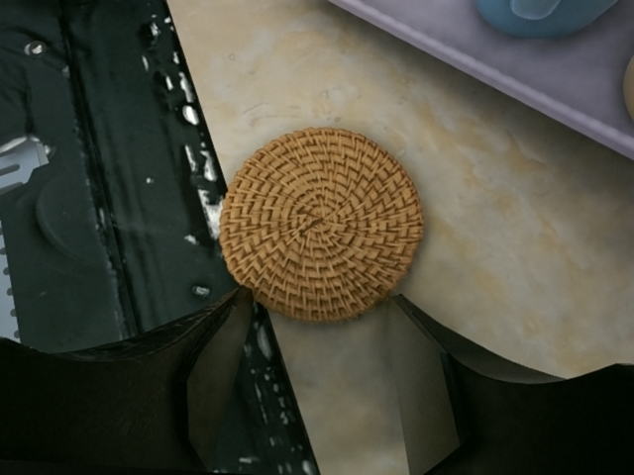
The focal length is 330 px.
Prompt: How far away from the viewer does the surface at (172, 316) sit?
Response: 160 mm

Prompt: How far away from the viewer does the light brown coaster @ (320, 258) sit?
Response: 156 mm

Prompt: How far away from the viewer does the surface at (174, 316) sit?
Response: 160 mm

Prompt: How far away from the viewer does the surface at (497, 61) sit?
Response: 151 mm

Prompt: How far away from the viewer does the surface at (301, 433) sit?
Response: 148 mm

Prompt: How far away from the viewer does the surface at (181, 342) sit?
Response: 88 mm

